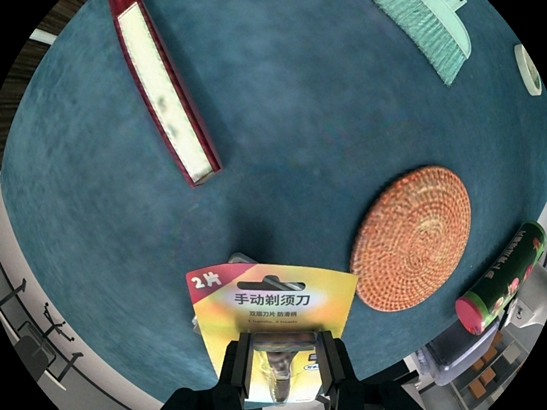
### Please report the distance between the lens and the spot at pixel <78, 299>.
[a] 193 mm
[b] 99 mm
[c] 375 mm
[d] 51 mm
[a]

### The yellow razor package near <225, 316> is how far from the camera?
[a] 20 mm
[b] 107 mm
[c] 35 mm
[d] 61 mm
[b]

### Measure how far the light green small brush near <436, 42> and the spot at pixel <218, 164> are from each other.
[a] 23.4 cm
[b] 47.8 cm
[a]

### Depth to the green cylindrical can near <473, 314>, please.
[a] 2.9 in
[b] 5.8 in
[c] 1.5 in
[b]

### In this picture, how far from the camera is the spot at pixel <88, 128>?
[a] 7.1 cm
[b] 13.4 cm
[b]

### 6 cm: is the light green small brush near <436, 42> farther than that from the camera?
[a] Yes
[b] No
[a]

